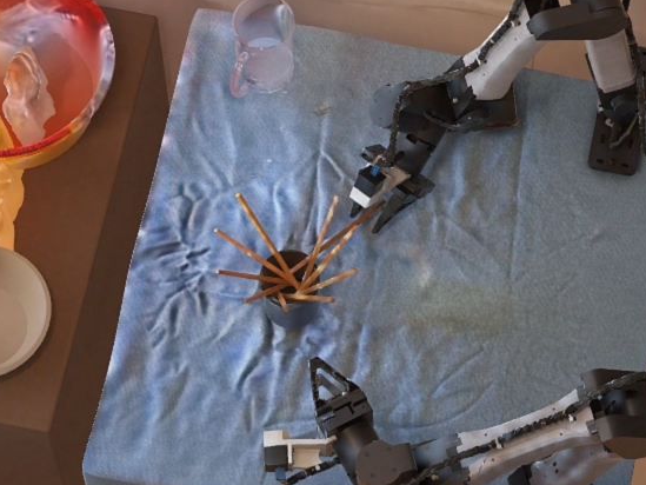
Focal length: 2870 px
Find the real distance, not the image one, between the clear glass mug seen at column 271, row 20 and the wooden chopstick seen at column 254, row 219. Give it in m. Roughly 0.36m.
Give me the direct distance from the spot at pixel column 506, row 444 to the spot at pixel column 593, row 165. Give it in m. Looks like 0.67m.
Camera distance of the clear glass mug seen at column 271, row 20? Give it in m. 4.06m or so.
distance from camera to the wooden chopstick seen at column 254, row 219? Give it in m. I'd estimate 3.84m.
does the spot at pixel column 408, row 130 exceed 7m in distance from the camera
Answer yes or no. no
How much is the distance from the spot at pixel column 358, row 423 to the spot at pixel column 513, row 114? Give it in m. About 0.69m apart.
